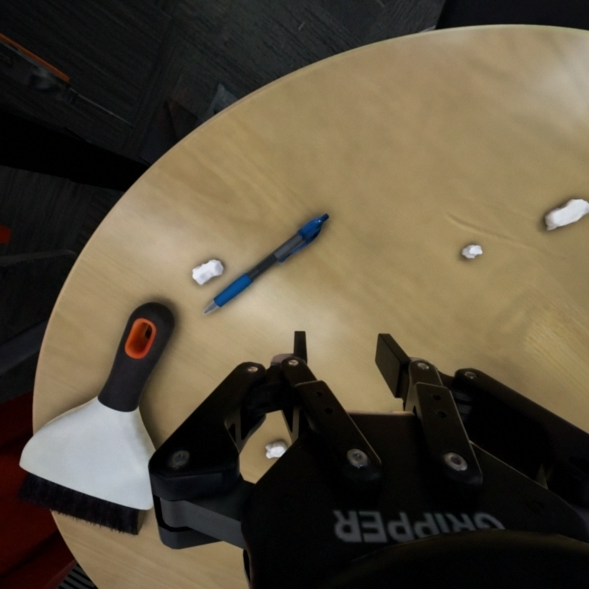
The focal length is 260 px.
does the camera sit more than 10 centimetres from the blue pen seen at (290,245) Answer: yes
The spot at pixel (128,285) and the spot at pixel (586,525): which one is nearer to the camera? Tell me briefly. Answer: Pretty sure it's the spot at pixel (586,525).
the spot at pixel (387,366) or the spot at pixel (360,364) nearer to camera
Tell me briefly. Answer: Closer: the spot at pixel (387,366)
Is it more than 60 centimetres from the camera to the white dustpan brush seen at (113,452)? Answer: no
